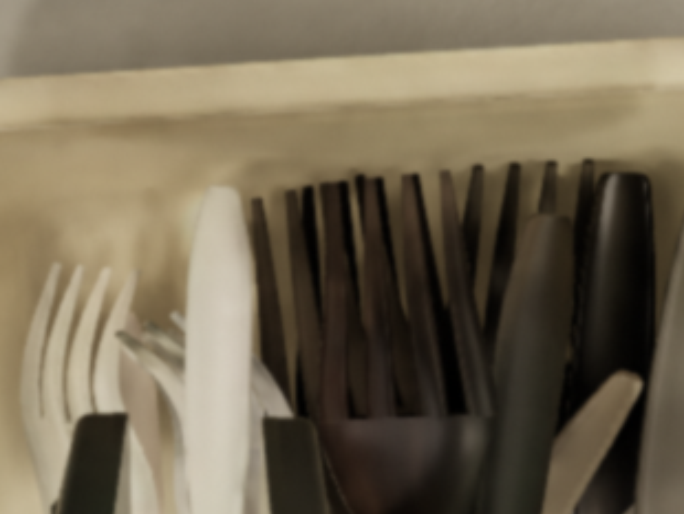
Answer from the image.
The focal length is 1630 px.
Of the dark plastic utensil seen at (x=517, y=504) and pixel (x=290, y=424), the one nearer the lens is pixel (x=290, y=424).
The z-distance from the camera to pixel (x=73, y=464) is 0.18 m.
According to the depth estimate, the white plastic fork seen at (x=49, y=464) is 0.27 m from the camera.
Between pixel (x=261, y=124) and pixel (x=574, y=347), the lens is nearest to pixel (x=261, y=124).
